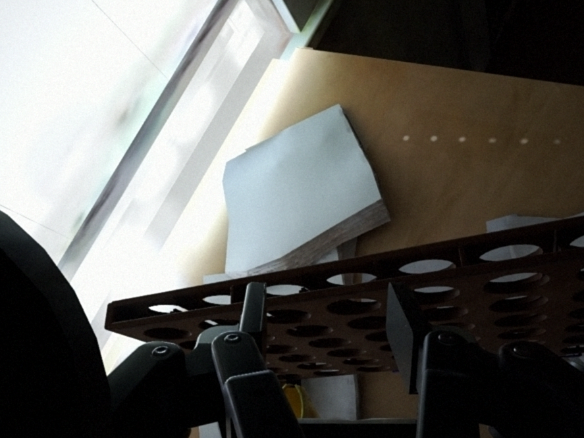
How much farther from the viewer is the point at (x=523, y=110) than the point at (x=550, y=371)?
(A) 22.1 cm
(B) 35.9 cm
(C) 13.7 cm
-> B
Tell me the distance from the camera to the point at (x=248, y=246).
(A) 92.9 cm
(B) 163.1 cm
(C) 52.9 cm
-> C
How far off is the point at (x=236, y=315) from whoever took this picture?
(A) 23.7 cm
(B) 15.1 cm
-> A
How far does the camera sit from the point at (x=581, y=91)?
(A) 46.3 cm
(B) 87.0 cm
-> A
